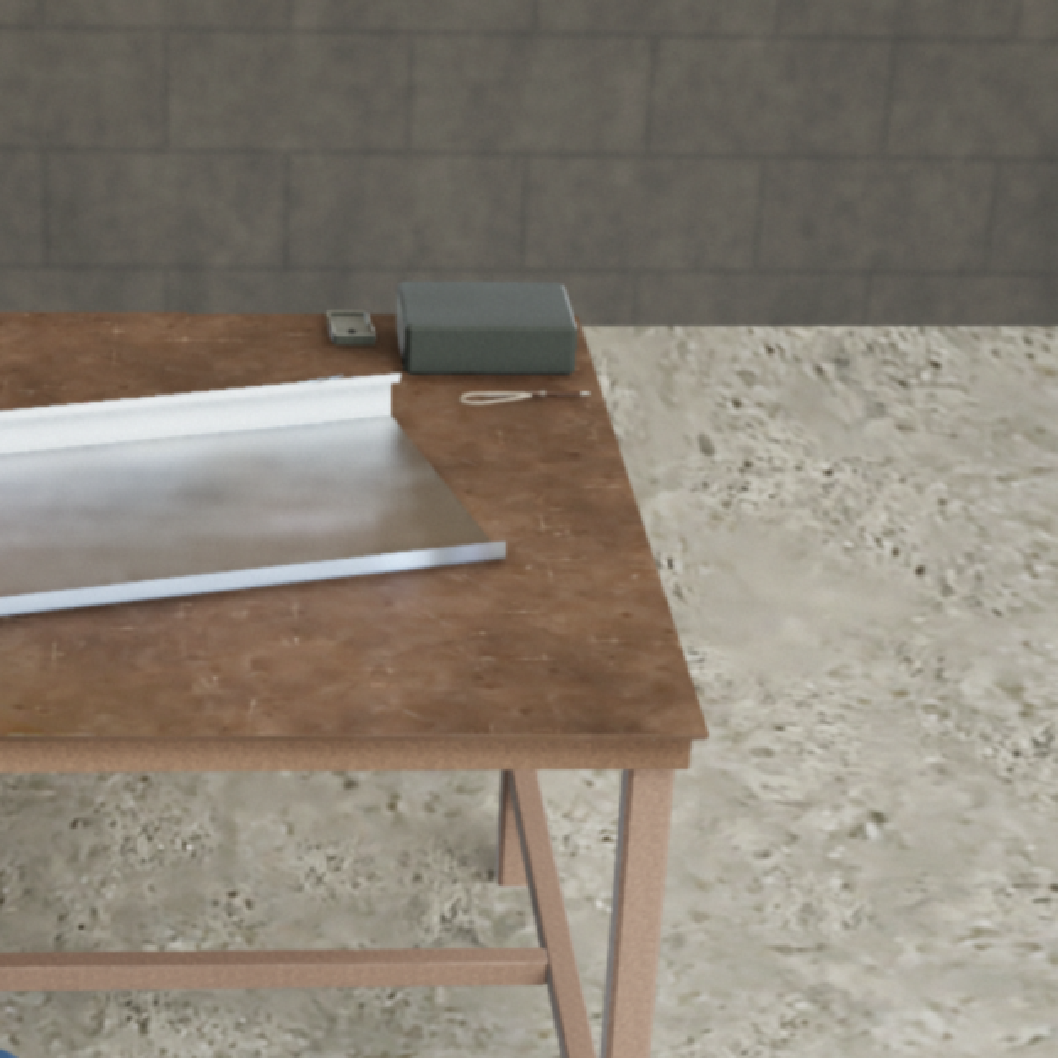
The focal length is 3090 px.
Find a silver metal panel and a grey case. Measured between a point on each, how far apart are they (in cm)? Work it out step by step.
Silver metal panel: pixel (329, 476), depth ≈ 298.1 cm
Grey case: pixel (448, 311), depth ≈ 322.8 cm
Difference in the image plane ≈ 22.0 cm
Depth difference = 322.8 - 298.1 = 24.7 cm
Straight-line distance = √(difference in the image plane² + depth difference²) = √(22.0² + 24.7²) = 33.1 cm
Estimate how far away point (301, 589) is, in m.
2.772
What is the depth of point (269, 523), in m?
2.884
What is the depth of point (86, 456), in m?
3.003
